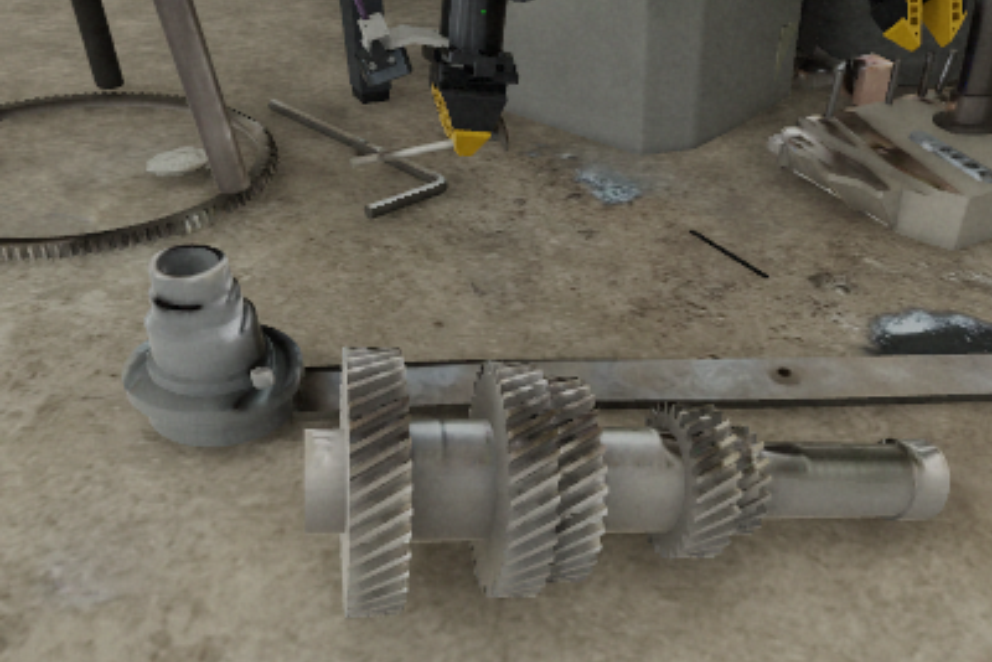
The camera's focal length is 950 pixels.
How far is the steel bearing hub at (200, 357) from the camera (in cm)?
67.1
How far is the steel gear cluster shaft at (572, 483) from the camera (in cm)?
63.1
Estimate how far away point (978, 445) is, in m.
0.791
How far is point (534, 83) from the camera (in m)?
1.237
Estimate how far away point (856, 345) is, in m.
0.896
